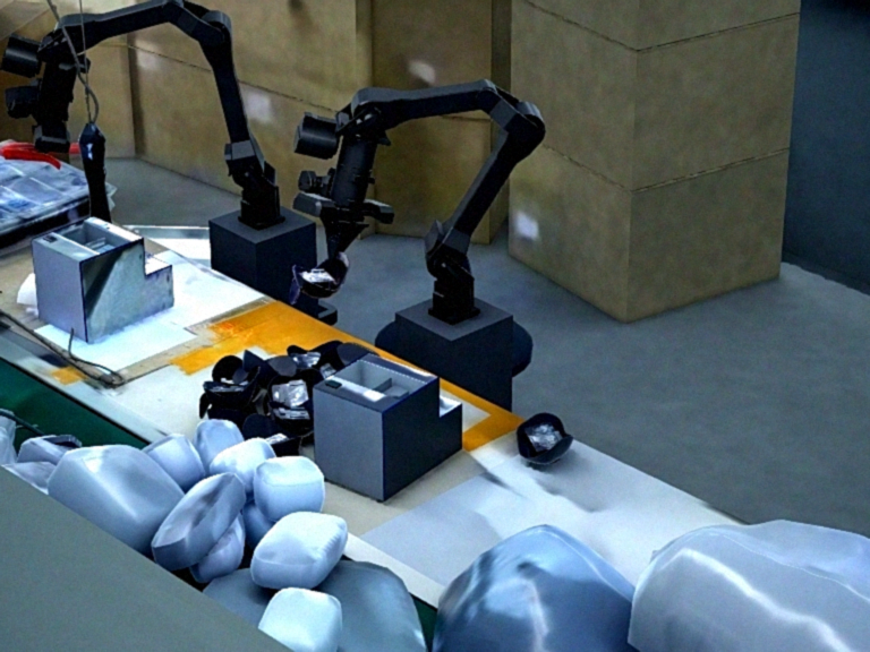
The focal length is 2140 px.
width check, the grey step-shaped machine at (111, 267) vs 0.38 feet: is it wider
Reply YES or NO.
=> YES
